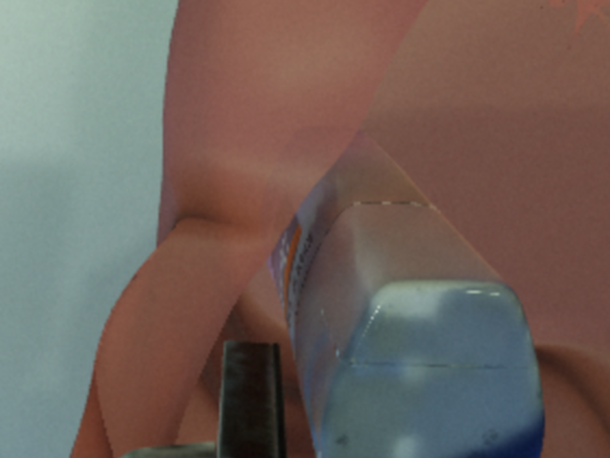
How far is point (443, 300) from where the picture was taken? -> ~0.165 metres
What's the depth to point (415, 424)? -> ~0.170 metres
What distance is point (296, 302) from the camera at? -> ~0.211 metres
